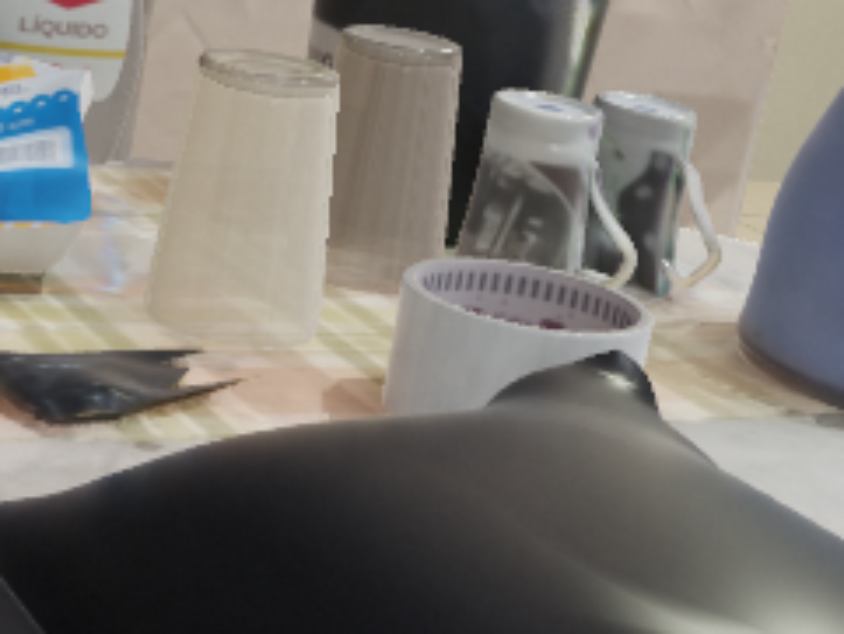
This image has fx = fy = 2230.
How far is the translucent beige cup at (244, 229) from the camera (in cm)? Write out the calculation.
Physical size ~ 11.5 cm
Edges: (225, 346), (274, 53)
Size in the image = sqrt((274 - 225)**2 + (346 - 53)**2) = 297 px
Distance = focal length * physical size / size in the image = 2230 * 11.5 / 297 = 86.3 cm
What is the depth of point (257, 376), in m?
0.785
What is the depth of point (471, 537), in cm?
50.3
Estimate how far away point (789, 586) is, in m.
0.503
